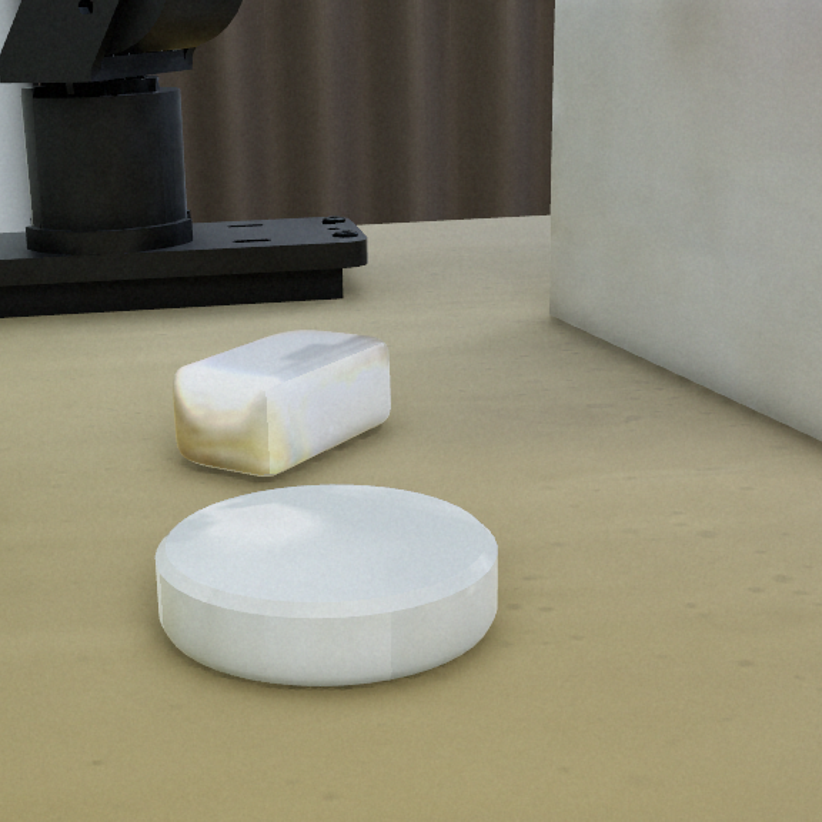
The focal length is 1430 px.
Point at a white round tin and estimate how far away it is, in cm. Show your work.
Location: (291, 568)
Endpoints: (157, 585), (497, 585)
Apparent span = 497 − 157 = 340 px
Physical span ≈ 6.1 cm
Distance = focal length × physical span / apparent span = 1430 × 6.1 / 340 = 25.7 cm
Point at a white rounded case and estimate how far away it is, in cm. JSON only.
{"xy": [256, 408], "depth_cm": 34.1}
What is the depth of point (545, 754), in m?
0.219
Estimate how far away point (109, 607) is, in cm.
27.9
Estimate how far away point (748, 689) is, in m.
0.237
